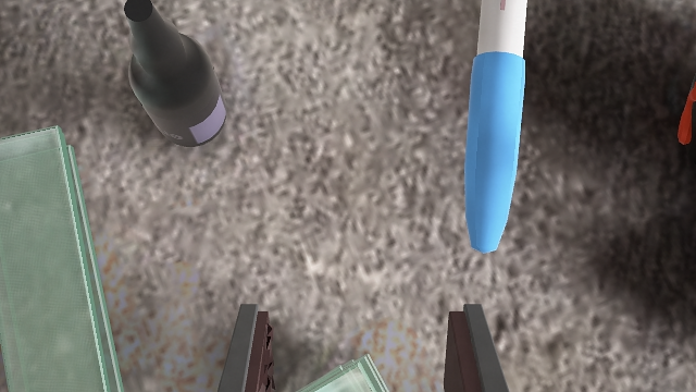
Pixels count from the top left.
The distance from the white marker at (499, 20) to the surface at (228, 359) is 107 millimetres.
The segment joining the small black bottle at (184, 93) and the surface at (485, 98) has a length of 91 millimetres.
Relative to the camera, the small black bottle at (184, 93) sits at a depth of 229 millimetres.
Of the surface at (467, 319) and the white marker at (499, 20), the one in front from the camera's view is the surface at (467, 319).
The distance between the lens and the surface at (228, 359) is 139 millimetres.
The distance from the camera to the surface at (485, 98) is 188 millimetres.
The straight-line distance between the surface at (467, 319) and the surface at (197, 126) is 135 millimetres.
